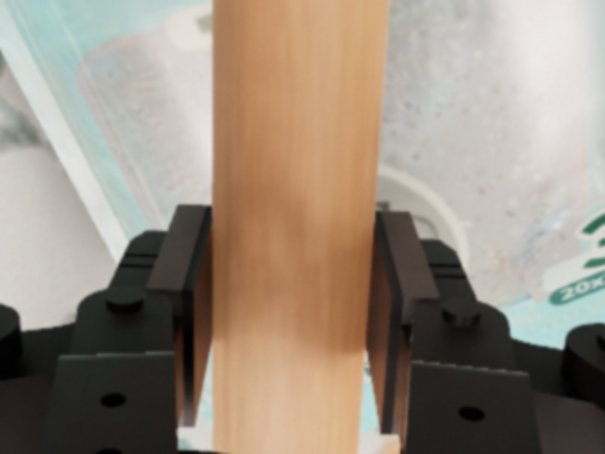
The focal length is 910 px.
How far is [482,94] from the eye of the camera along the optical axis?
21.9cm

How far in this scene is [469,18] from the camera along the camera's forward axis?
0.211m

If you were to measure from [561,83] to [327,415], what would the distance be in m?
0.111

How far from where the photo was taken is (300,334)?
0.145 metres

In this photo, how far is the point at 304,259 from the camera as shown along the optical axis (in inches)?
5.50

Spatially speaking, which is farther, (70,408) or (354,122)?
(354,122)

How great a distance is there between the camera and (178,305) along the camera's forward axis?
0.124 meters

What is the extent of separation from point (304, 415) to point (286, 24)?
0.209 feet

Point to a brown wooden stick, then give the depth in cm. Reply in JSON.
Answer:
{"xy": [320, 158], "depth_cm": 13.4}

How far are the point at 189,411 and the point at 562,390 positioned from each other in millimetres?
52

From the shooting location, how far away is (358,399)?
158mm

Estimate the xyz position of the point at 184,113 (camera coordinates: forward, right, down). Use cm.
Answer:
(22.1, -2.9, -2.7)

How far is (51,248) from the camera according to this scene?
0.866 ft

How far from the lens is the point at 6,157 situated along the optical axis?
251mm

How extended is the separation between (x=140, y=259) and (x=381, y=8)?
0.173ft

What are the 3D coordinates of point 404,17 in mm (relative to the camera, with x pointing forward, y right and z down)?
(210, 23, -48)
